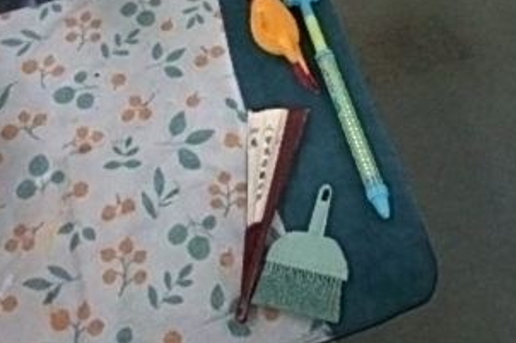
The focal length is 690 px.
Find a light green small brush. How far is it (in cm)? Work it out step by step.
Location: (318, 302)
Edge pixels: (294, 311), (325, 184)
Apparent size = √((325 - 294)² + (311 - 184)²) = 131 px
Real size ≈ 18.9 cm
Depth = focal length × real size / apparent size = 690 × 18.9 / 131 = 99.5 cm
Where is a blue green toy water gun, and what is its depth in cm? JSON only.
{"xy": [364, 156], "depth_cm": 103.9}
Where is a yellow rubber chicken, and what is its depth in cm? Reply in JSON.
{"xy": [267, 19], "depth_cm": 111.1}
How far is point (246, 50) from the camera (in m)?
1.176
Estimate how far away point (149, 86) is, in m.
1.139
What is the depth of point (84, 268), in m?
0.982
